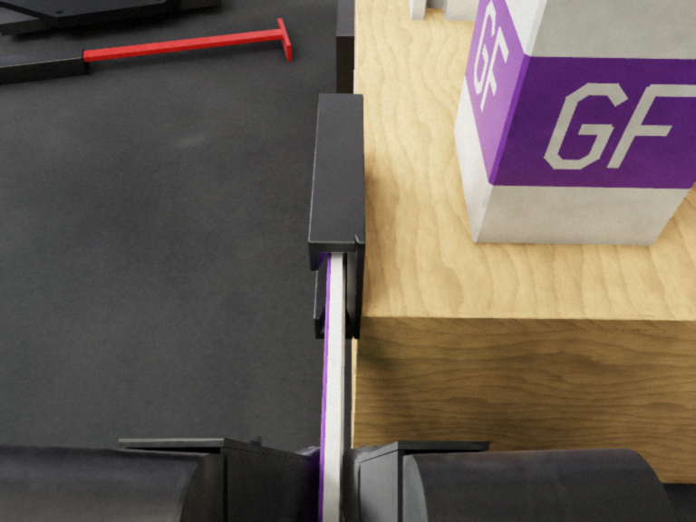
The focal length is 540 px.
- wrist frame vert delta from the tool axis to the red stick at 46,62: up 19.0 centimeters
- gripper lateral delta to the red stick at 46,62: left 22.7 centimeters
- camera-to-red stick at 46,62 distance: 41.1 centimeters
